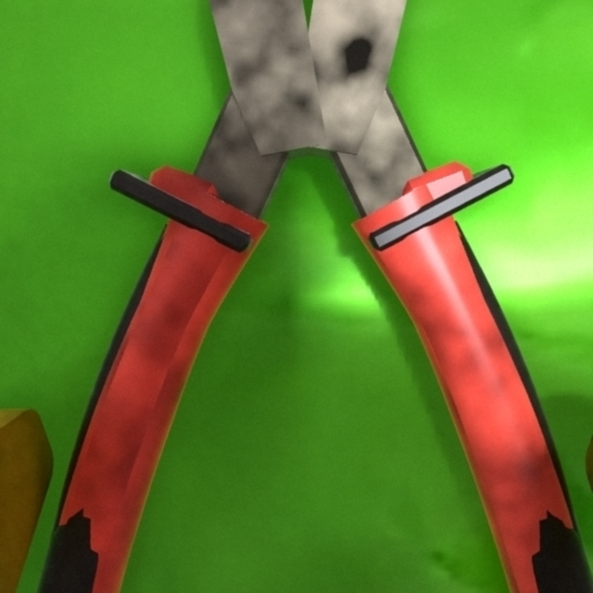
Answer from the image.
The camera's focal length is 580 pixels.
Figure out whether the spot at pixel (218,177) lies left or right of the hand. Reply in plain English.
For alignment with the spot at pixel (218,177), the direction of travel is left.

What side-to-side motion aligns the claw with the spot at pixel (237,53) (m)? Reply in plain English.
The side offset from the fingertips to the spot at pixel (237,53) works out to 0.012 metres left.

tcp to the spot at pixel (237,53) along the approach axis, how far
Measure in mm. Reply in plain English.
In the pointing direction, the distance still to close between the jaws and the spot at pixel (237,53) is 22 millimetres.

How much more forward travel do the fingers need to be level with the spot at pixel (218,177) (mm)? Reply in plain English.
The along-axis distance from the fingertips to the spot at pixel (218,177) works out to 15 millimetres.

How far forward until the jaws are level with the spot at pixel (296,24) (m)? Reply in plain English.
Looking down the gripper's axis, the fingertips are behind the spot at pixel (296,24) by 0.023 metres.

